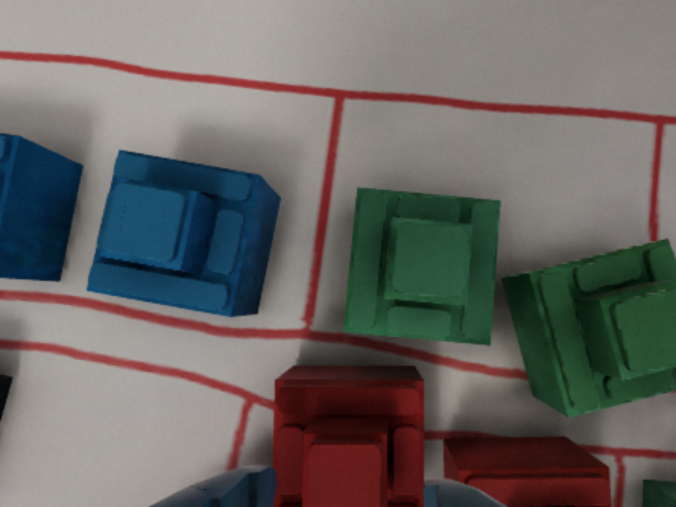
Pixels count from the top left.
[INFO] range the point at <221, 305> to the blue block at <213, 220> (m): 0.02
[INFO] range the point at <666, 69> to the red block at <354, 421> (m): 0.13
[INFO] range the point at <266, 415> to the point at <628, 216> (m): 0.11
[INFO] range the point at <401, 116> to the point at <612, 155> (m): 0.06
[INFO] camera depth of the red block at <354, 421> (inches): 3
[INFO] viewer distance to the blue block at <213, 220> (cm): 9
